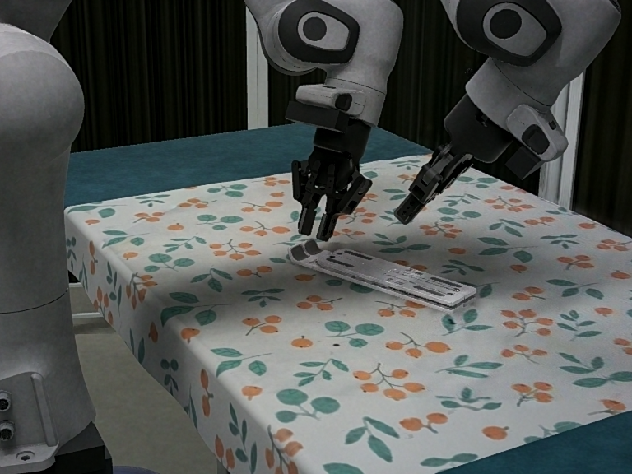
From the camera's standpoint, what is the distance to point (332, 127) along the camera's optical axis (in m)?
1.398

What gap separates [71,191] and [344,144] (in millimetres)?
547

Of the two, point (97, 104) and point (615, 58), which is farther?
point (97, 104)

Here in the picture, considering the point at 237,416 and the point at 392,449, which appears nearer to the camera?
the point at 392,449

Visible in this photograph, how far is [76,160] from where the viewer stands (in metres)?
1.928

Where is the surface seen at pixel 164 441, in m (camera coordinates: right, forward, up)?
(-0.345, 2.385, -0.467)

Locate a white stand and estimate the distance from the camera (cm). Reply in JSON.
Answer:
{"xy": [409, 282], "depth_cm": 135.2}

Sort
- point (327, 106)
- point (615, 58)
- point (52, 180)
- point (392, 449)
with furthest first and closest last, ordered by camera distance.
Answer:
1. point (615, 58)
2. point (327, 106)
3. point (392, 449)
4. point (52, 180)

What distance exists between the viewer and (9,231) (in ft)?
2.924

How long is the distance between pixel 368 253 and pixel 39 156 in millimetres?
740

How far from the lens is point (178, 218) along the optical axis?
162.9 cm

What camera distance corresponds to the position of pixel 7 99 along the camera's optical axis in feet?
2.592

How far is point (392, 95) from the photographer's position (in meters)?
2.575

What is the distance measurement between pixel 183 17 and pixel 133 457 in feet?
3.601

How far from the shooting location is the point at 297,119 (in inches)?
56.58

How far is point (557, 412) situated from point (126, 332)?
0.617 metres

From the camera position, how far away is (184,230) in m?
1.577

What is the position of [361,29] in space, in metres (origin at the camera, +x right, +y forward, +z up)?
(0.063, 1.438, 0.285)
